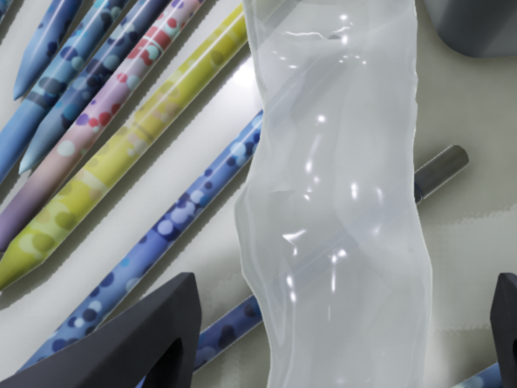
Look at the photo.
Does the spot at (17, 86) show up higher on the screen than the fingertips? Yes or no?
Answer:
Yes.
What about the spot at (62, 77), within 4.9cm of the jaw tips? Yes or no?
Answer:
No.
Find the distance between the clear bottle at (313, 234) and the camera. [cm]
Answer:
11.3cm.
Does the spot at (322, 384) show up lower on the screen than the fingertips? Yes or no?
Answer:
Yes.
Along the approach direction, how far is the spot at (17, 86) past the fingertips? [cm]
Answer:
6.2cm.
